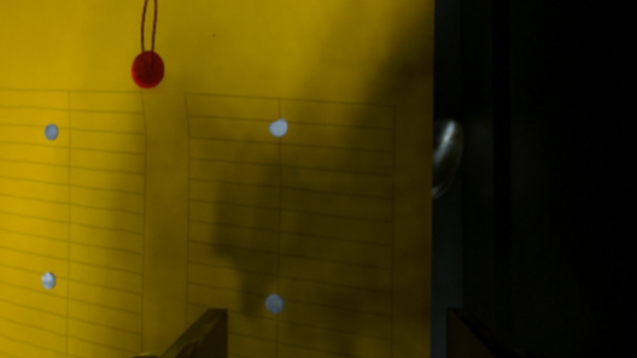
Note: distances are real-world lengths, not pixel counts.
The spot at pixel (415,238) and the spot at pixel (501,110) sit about 95 mm from each other.
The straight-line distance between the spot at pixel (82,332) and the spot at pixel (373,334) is 143 mm.
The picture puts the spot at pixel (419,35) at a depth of 126 mm.
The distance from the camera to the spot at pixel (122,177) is 154 mm.
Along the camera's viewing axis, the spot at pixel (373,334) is 125 mm out.
